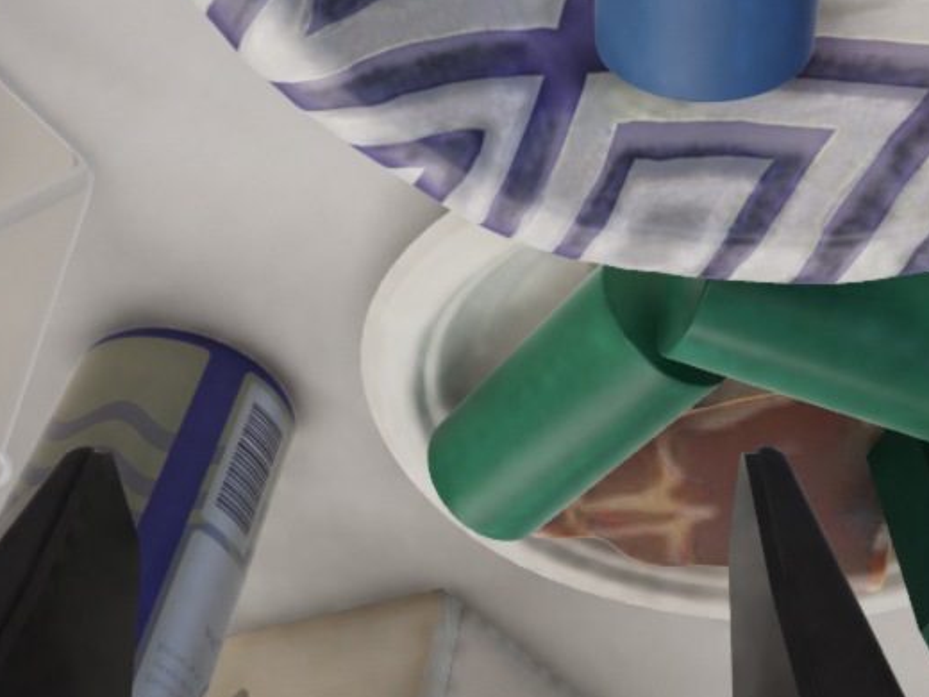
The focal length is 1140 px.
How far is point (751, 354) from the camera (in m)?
0.17
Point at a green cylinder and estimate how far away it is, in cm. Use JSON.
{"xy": [572, 404], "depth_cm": 19.8}
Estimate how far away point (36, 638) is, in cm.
7.1
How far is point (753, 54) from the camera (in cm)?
14.1
